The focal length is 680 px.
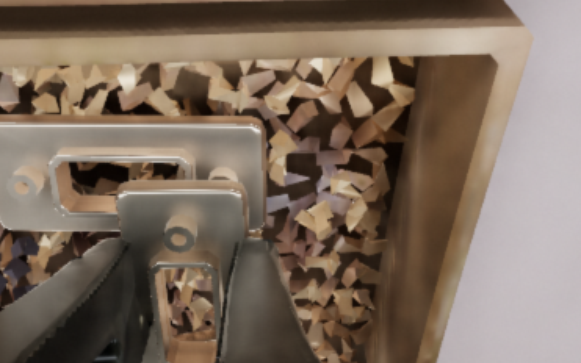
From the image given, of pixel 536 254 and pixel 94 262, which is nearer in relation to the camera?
pixel 94 262

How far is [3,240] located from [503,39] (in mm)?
85

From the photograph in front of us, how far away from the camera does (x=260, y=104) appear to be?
100 mm

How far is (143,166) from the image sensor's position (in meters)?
0.104

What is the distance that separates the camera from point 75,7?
72 millimetres

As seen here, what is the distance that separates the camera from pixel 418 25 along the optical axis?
0.066m

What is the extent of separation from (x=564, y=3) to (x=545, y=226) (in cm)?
4.2

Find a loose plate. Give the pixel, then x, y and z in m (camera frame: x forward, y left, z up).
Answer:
(234, 146), at (0.093, 0.008, 0.005)

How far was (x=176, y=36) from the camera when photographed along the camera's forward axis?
0.065 meters

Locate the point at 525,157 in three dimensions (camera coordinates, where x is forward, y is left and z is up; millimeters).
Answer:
(116, -40, 4)

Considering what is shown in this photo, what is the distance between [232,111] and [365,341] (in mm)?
58

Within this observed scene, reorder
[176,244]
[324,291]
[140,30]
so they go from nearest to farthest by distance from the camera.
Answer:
[140,30] → [176,244] → [324,291]

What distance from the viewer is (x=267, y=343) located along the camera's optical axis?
6.3cm

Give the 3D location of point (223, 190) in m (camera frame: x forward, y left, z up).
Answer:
(0.089, 0.009, -0.001)

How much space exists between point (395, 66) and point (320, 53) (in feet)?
0.119

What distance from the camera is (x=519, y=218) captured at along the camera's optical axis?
0.403ft

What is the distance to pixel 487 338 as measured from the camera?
5.51 inches

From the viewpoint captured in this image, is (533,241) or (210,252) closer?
(210,252)
